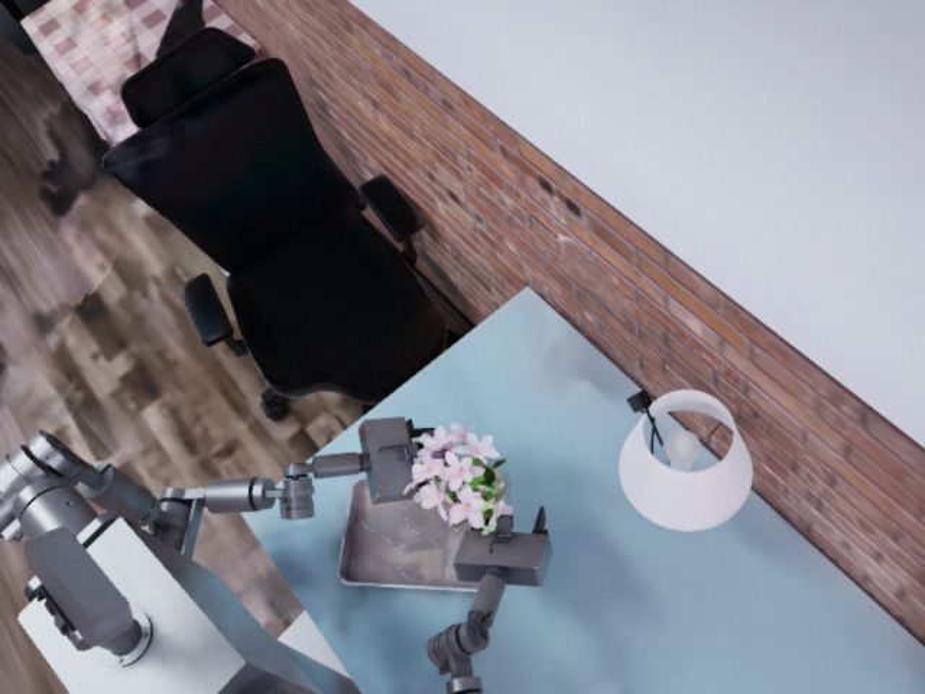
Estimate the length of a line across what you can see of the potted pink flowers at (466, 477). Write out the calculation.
True span: about 18.9 cm
Edge pixels: (414, 462), (507, 490)
Span in the image = sqrt((507 - 414)^2 + (490 - 462)^2) = 97 px
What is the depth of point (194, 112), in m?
2.135
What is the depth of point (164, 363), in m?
2.971
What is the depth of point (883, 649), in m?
1.454
